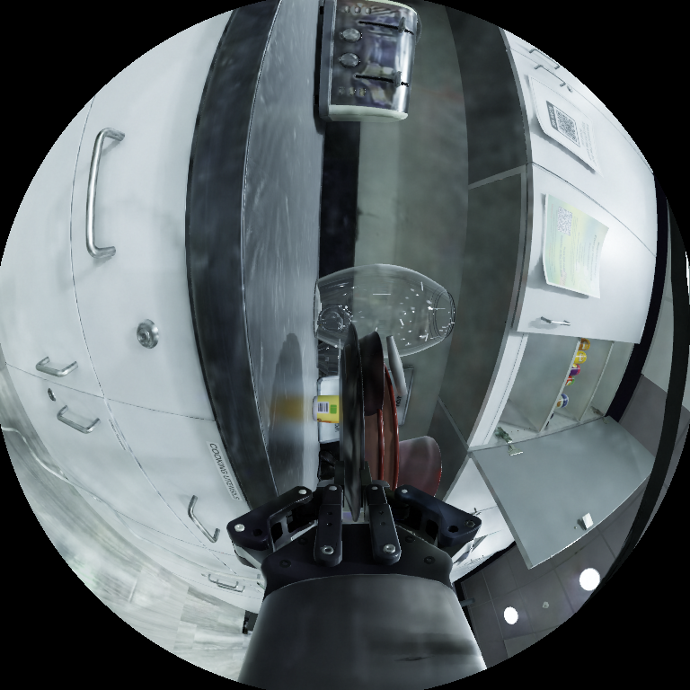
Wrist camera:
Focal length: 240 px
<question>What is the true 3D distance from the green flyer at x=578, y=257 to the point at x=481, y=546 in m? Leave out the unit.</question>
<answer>1.641</answer>
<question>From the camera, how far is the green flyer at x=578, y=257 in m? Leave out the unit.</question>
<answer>0.380</answer>
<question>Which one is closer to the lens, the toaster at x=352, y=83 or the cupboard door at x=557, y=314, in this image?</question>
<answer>toaster</answer>
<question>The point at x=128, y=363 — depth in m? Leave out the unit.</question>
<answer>0.157</answer>
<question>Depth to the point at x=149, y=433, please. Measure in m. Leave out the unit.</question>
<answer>0.189</answer>
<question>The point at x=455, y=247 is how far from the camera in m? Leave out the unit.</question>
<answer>0.680</answer>
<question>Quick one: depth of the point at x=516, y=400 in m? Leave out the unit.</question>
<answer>0.803</answer>
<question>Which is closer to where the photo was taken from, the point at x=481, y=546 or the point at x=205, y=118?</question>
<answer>point at x=205, y=118</answer>
